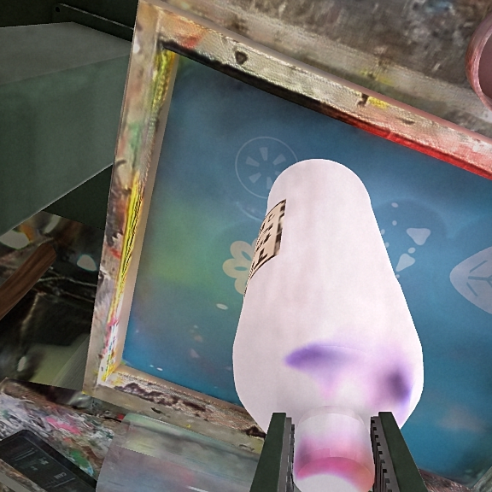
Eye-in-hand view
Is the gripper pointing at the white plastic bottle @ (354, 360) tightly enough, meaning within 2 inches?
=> yes
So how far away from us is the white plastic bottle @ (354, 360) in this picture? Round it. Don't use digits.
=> six inches
